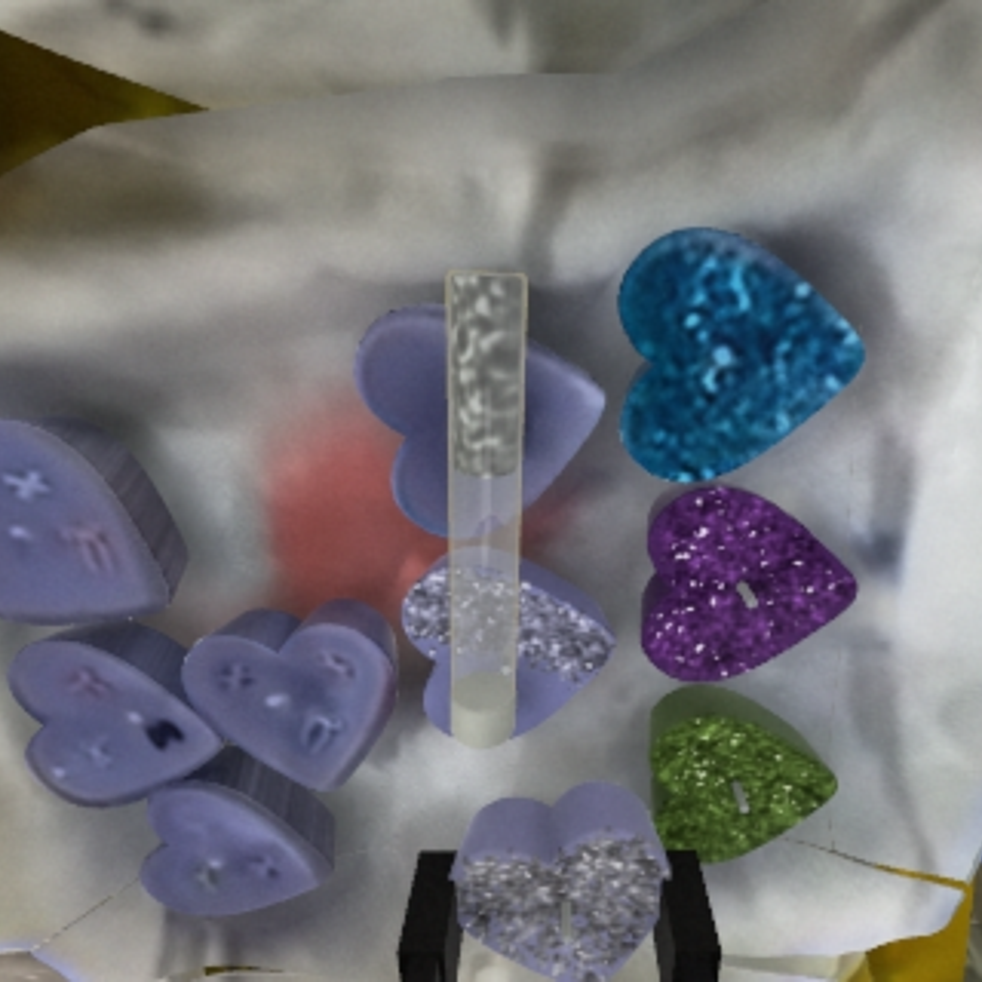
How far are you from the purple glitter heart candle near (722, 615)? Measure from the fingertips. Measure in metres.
0.057 metres
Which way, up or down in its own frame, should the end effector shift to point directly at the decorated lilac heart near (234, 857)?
Down
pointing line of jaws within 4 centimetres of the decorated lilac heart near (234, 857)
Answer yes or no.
No
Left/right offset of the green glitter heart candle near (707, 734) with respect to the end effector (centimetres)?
2.9 centimetres to the right
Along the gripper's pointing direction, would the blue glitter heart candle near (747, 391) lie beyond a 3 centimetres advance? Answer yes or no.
No
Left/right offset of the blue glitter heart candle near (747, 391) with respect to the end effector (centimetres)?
2.9 centimetres to the right
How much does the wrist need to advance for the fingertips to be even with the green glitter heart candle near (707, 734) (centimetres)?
1.6 centimetres
